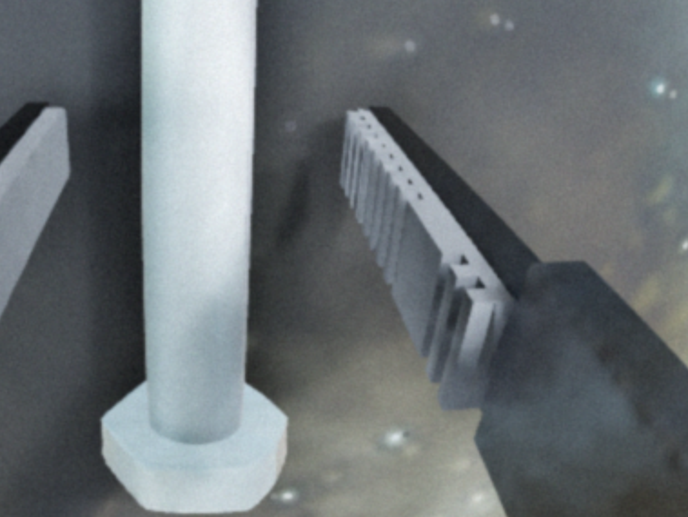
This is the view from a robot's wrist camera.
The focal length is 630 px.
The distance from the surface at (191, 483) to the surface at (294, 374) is 3.8 cm.
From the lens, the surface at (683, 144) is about 13.1 cm away.
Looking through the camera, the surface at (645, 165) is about 13.1 cm away.
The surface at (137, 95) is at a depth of 10.2 cm.
